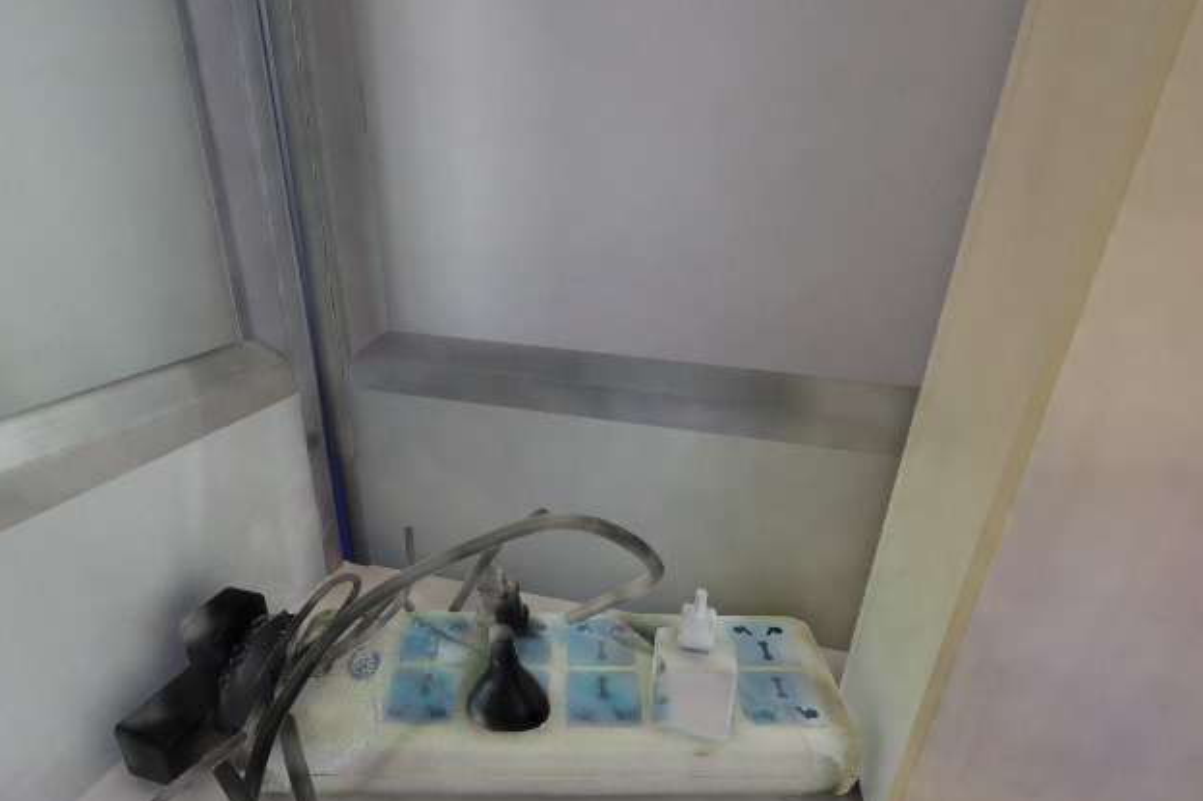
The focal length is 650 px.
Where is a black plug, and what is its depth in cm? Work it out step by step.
Position in the image: (489, 705)
Opposite edges: (465, 703), (528, 669)
Span in pixels = √((528 - 465)² + (703 - 669)²) = 72 px
Real span ≈ 3.0 cm
Distance = focal length · real span / span in pixels = 650 · 3.0 / 72 = 27.1 cm
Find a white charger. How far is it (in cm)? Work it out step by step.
Position in the image: (676, 695)
Opposite edges: (652, 677), (733, 689)
Span in pixels = √((733 - 652)² + (689 - 677)²) = 82 px
Real span ≈ 3.3 cm
Distance = focal length · real span / span in pixels = 650 · 3.3 / 82 = 26.2 cm
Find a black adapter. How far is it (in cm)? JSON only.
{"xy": [168, 738], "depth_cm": 27.2}
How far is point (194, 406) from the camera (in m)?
0.306
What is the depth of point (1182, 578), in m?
0.193
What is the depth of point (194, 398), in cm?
30.5
